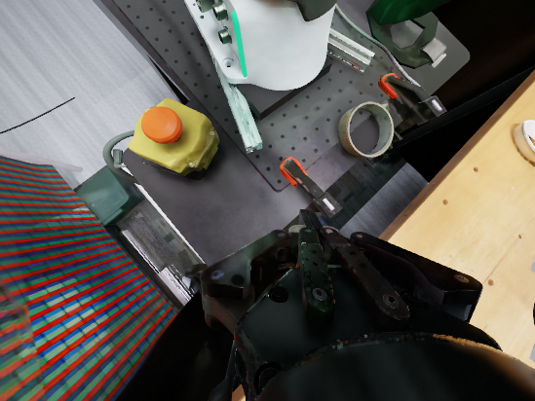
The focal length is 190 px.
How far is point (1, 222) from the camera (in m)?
0.574
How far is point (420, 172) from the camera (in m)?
1.207
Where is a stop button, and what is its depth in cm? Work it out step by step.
Location: (182, 140)
Endpoints: (160, 170), (190, 108)
Span in pixels = √((190 − 160)² + (170 − 108)²) = 69 px
Actual span ≈ 9.0 cm
Distance = focal length × actual span / span in pixels = 190 × 9.0 / 69 = 24.8 cm
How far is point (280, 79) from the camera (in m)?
0.249
